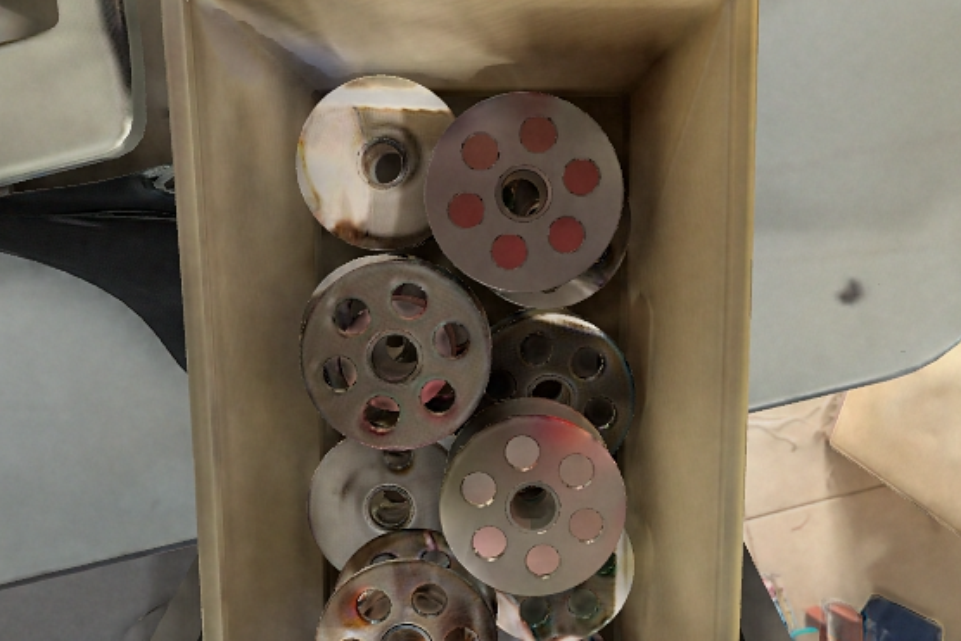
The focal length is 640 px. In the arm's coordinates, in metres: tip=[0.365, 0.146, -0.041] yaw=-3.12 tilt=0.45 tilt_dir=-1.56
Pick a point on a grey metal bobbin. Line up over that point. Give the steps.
Grey metal bobbin: at (356, 341)
Spot straight below the gripper: (475, 546)
Offset right in the image ≈ -0.015 m
Offset up in the image ≈ 0.034 m
Image right, in the arm's axes = (cos(yaw), sin(yaw)) = (cos(-3.12), sin(-3.12)) = (-1.000, -0.022)
Image up, in the arm's axes = (-sin(yaw), cos(yaw)) = (0.022, -1.000)
Move = offset right × image right + offset up × image up = -0.015 × (-1.000, -0.022) + 0.034 × (0.022, -1.000) = (0.016, -0.034) m
Goal = tip + move = (0.365, 0.146) + (0.016, -0.034) = (0.381, 0.112) m
Length of the move = √(0.016² + (-0.034)²) = 0.038 m
Lined up to begin with (within 0.02 m)? 0.038 ≥ 0.02, so no
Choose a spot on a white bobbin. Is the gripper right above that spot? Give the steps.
White bobbin: at (350, 209)
Spot straight below the gripper: (475, 546)
Offset right in the image ≈ -0.019 m
Offset up in the image ≈ 0.052 m
Image right, in the arm's axes = (cos(yaw), sin(yaw)) = (cos(-3.12), sin(-3.12)) = (-1.000, -0.022)
Image up, in the arm's axes = (-sin(yaw), cos(yaw)) = (0.022, -1.000)
Move = offset right × image right + offset up × image up = -0.019 × (-1.000, -0.022) + 0.052 × (0.022, -1.000) = (0.020, -0.052) m
Goal = tip + move = (0.365, 0.146) + (0.020, -0.052) = (0.385, 0.094) m
Length of the move = √(0.020² + (-0.052)²) = 0.056 m
Lined up (within 0.02 m)? 0.056 ≥ 0.02, so no
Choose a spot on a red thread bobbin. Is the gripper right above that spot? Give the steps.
Red thread bobbin: at (522, 263)
Spot straight below the gripper: (475, 546)
Offset right in the image ≈ 0.007 m
Offset up in the image ≈ 0.045 m
Image right, in the arm's axes = (cos(yaw), sin(yaw)) = (cos(-3.12), sin(-3.12)) = (-1.000, -0.022)
Image up, in the arm's axes = (-sin(yaw), cos(yaw)) = (0.022, -1.000)
Move = offset right × image right + offset up × image up = 0.007 × (-1.000, -0.022) + 0.045 × (0.022, -1.000) = (-0.006, -0.045) m
Goal = tip + move = (0.365, 0.146) + (-0.006, -0.045) = (0.359, 0.101) m
Length of the move = √((-0.006)² + (-0.045)²) = 0.045 m
Lined up (within 0.02 m)? 0.045 ≥ 0.02, so no
